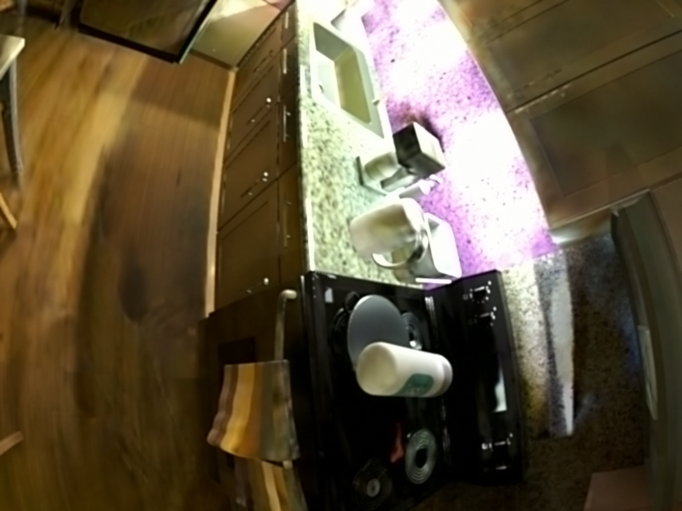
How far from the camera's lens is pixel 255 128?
1.440 metres

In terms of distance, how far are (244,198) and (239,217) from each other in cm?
8.4

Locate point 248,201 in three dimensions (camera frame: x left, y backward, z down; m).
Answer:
(0.393, -1.329, -0.230)

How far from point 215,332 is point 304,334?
537 millimetres

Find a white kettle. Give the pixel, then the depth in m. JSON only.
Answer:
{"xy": [373, 225], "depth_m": 1.012}

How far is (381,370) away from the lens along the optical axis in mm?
690

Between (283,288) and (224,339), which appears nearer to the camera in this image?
(283,288)

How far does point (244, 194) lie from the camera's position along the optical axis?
1.307m

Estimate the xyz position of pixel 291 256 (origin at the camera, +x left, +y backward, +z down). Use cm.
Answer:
(15.6, -101.6, 0.3)

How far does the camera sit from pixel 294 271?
0.989m

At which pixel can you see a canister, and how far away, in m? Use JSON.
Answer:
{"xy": [430, 378], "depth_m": 0.756}

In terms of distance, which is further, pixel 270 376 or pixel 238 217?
pixel 238 217

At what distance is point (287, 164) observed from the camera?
114.0cm

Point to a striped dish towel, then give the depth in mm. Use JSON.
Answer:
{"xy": [263, 434], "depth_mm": 700}

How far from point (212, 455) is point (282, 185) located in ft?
3.788

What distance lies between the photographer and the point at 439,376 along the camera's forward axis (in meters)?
0.785

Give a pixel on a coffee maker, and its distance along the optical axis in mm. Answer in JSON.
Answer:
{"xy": [419, 160], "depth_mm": 1074}

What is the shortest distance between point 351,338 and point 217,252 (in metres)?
0.972

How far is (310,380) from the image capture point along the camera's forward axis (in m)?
0.773

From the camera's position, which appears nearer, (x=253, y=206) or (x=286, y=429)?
(x=286, y=429)

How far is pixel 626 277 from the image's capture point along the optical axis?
0.730 metres
